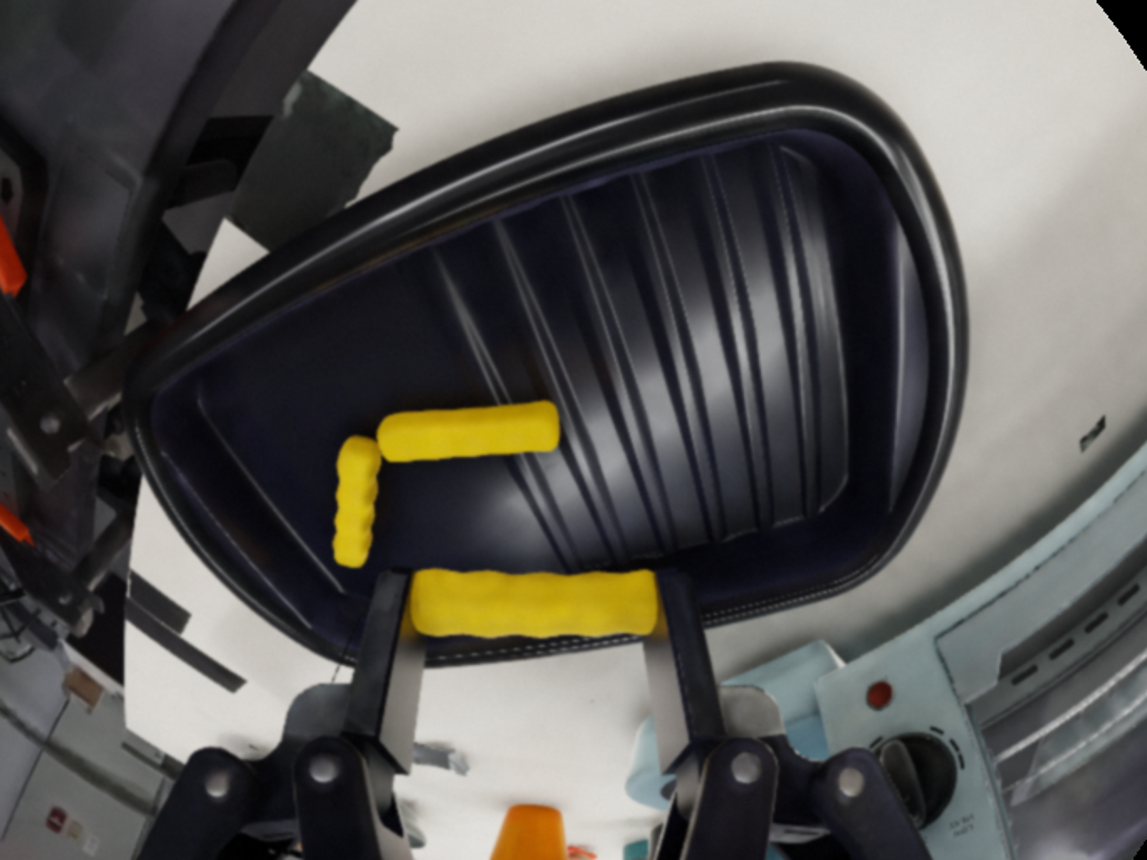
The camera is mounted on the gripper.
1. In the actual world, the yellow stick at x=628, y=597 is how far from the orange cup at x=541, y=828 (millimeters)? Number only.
393
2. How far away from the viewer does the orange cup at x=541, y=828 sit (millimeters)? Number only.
349
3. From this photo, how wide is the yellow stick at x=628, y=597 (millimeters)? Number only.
13
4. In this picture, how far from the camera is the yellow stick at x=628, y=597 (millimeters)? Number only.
95
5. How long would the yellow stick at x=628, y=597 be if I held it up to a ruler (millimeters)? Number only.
48
